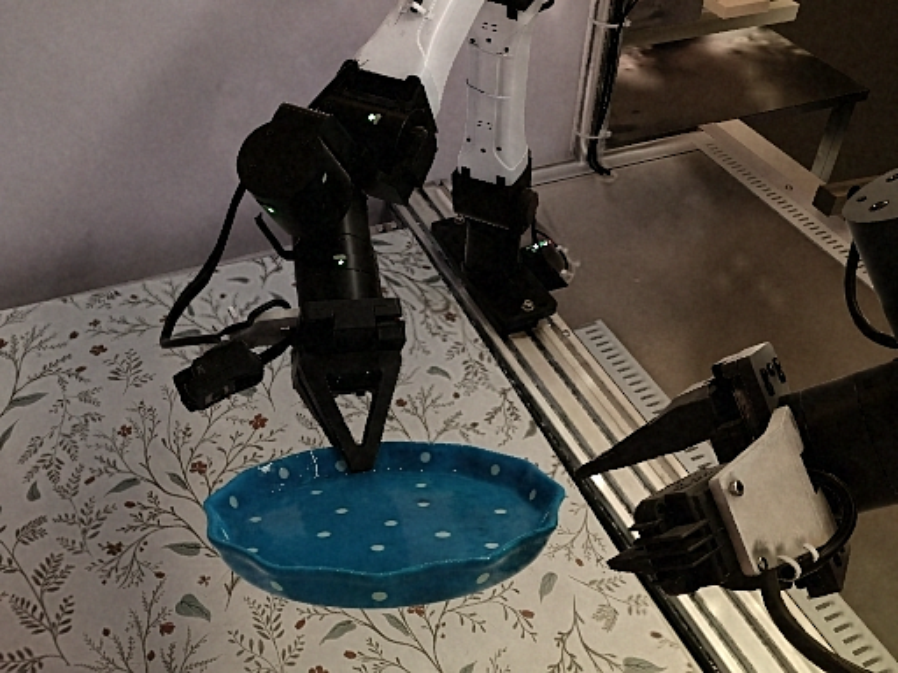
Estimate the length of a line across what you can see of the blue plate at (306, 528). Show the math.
Real span ≈ 18.2 cm
Edges: (206, 538), (559, 513)
Span in the image = √((559 - 206)² + (538 - 513)²) = 354 px
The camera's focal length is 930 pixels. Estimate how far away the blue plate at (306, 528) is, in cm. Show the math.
Depth = focal length · real span / span in the image = 930 · 18.2 / 354 = 47.8 cm
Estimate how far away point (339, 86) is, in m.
0.668
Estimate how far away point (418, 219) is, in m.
1.196
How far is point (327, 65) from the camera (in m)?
1.083
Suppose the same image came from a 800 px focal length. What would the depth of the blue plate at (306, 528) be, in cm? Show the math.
Depth = focal length · real span / span in the image = 800 · 18.2 / 354 = 41.1 cm
